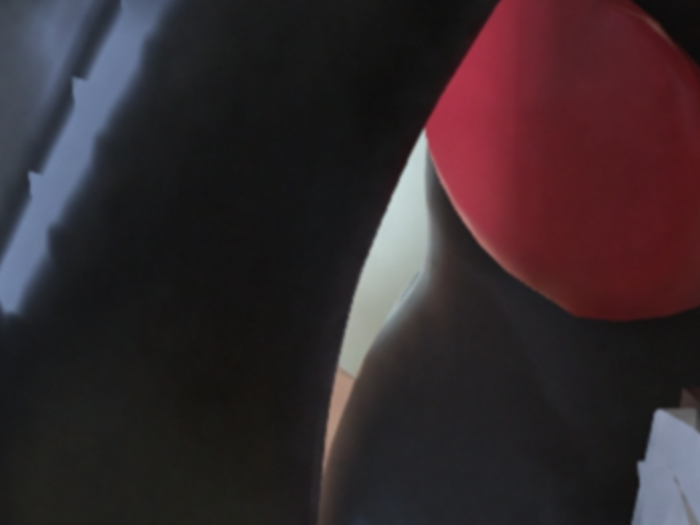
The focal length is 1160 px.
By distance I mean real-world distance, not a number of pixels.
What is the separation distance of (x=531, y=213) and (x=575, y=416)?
0.027 meters

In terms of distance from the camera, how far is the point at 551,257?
101 millimetres

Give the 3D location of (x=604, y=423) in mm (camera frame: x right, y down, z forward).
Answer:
(24, 16, 116)

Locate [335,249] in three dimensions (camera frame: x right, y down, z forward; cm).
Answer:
(-0.1, -0.1, 6.5)

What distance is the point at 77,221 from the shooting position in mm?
61

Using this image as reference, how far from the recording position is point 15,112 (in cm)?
6.5

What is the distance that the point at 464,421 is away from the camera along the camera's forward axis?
134 millimetres

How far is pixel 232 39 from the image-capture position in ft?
0.194

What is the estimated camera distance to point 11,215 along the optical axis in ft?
0.206

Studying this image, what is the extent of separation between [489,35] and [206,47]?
5.2 cm

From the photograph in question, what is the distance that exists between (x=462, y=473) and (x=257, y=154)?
0.080 metres

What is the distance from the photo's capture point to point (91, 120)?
0.061 m

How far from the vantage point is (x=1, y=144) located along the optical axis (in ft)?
0.213

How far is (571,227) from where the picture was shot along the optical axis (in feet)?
0.323

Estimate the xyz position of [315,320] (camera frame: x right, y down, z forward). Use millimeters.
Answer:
(-2, 3, 67)
